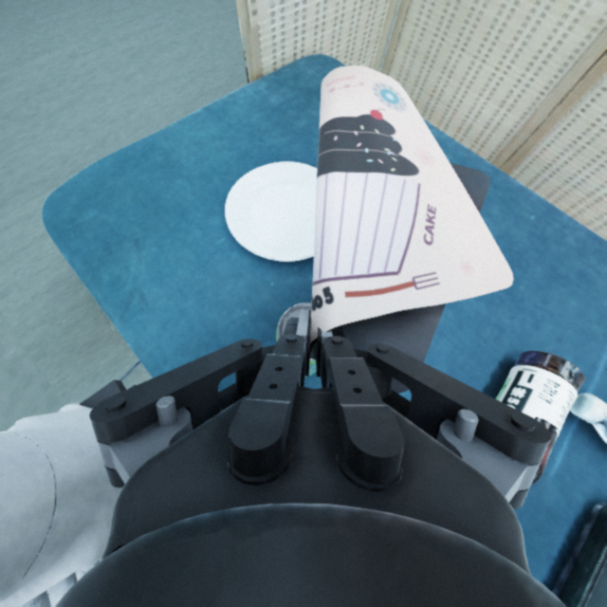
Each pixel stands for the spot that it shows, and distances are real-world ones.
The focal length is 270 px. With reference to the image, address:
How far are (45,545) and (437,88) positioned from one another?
3.782 feet

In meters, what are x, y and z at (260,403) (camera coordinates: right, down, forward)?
(-0.011, 0.025, 0.067)

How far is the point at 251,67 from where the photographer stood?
572mm

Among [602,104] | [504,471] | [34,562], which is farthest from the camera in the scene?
[602,104]

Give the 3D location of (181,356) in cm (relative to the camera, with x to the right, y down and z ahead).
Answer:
(-16.9, 7.3, 36.7)

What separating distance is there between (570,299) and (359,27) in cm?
79.4

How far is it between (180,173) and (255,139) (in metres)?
0.159

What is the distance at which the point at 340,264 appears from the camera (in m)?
0.139

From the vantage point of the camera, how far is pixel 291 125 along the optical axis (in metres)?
0.539

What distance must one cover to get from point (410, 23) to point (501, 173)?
1.841 feet

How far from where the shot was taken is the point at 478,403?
0.080 meters

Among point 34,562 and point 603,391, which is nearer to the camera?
point 34,562

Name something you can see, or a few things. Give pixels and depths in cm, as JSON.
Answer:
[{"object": "pink folded card", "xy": [366, 278], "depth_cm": 13.6}]

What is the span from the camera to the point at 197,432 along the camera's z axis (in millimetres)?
69

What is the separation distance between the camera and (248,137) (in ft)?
1.712

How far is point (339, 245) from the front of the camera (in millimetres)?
144

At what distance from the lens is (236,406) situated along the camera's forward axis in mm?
78

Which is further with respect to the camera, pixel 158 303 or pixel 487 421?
pixel 158 303
